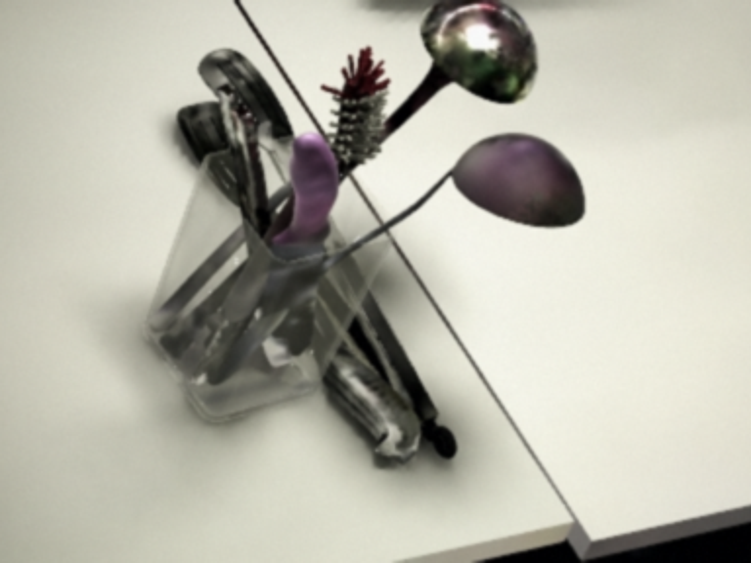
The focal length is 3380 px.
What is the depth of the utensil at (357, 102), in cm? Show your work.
Real size ≈ 7.1 cm
Edge pixels: (352, 56), (364, 163)
Size in pixels = sqrt((364 - 352)^2 + (163 - 56)^2) = 108 px
Depth = focal length * real size / size in pixels = 3380 * 7.1 / 108 = 222.2 cm
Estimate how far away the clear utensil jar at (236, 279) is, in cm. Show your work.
Real size ≈ 13.0 cm
Edge pixels: (168, 255), (351, 321)
Size in pixels = sqrt((351 - 168)^2 + (321 - 255)^2) = 195 px
Depth = focal length * real size / size in pixels = 3380 * 13.0 / 195 = 225.3 cm
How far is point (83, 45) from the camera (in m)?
2.50
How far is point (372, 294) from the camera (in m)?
2.35
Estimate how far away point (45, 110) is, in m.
2.43
